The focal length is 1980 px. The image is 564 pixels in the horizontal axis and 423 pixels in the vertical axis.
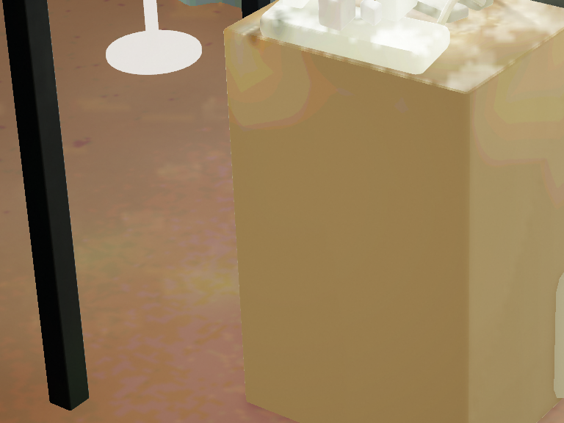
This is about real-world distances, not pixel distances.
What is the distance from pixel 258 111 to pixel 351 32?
0.596 ft

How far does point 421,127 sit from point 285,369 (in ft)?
1.535

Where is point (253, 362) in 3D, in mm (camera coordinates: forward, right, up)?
(2635, -38, -201)

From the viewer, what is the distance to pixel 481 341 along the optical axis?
2411mm

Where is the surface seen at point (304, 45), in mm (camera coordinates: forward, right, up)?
(2357, 27, 198)

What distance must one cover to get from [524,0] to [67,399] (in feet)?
2.675

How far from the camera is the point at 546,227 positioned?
2475mm

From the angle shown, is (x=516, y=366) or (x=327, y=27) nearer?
(x=327, y=27)

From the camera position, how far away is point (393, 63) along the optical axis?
7.497ft

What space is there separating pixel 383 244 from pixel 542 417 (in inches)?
15.29

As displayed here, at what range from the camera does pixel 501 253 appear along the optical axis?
7.856 feet

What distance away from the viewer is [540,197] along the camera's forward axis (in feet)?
8.000

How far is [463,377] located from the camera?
2409mm

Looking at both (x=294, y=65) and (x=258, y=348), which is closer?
(x=294, y=65)

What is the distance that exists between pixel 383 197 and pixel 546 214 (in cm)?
22.9

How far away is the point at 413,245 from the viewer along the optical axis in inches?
93.29

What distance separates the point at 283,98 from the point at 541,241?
376 mm

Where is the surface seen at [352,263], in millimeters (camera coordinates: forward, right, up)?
(2445, 88, -64)

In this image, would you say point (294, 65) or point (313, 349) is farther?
point (313, 349)

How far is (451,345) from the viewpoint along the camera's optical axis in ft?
7.873

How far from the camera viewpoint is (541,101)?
7.789 ft
